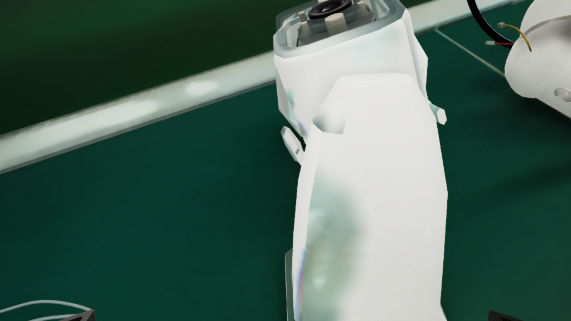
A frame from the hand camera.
Input: Compute the depth of pixel (156, 318) in camera coordinates. (in cm) A rough figure will do. Reply in plain English.
Output: Somewhere near 27 cm.
Input: what is distance of pixel (122, 229) to the camera
(in cm) A rough figure will do. Reply in plain English.
Output: 31 cm from the camera.
Input: Can you see whether pixel (150, 305) or pixel (444, 29) is farther from the camera? Reply in plain English.
Output: Farther: pixel (444, 29)
Input: What's the distance from my viewpoint to pixel (293, 74) in cm? A rough figure will do. Reply in plain English.
Output: Looks like 21 cm.
Input: Does pixel (223, 200) appear closer to the camera than pixel (339, 308) in this picture?
Output: No
